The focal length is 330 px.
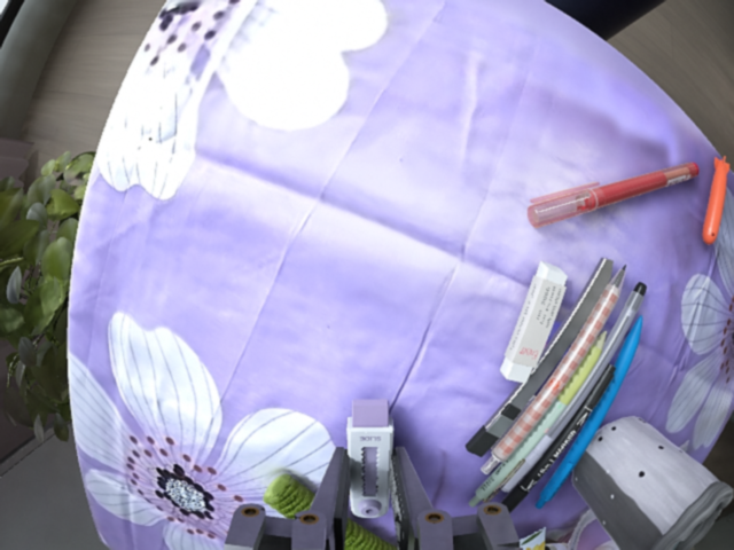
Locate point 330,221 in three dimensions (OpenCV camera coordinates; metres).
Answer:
(-0.016, -0.024, 0.143)

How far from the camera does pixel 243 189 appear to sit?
0.461ft

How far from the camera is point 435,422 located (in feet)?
0.520

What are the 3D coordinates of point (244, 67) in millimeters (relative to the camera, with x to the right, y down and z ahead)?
(-60, -103, 131)

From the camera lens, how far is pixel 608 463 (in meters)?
0.132

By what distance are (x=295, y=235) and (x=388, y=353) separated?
70mm

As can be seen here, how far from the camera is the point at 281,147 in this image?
5.42 inches

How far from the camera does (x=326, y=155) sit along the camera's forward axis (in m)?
0.138

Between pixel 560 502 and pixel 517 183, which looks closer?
pixel 517 183

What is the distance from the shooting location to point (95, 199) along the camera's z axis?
0.140 meters

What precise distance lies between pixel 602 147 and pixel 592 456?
7.21 inches

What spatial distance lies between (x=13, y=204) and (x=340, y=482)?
57.7cm

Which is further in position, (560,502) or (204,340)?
(560,502)

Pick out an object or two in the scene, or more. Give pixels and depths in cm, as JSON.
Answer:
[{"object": "silver utility knife", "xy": [600, 274], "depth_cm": 14.1}, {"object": "white eraser", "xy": [554, 282], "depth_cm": 13.7}, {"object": "red gel pen", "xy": [629, 185], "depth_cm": 12.9}]

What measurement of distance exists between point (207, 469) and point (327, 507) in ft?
0.398

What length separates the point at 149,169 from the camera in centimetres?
13.8

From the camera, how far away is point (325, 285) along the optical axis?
14.7cm
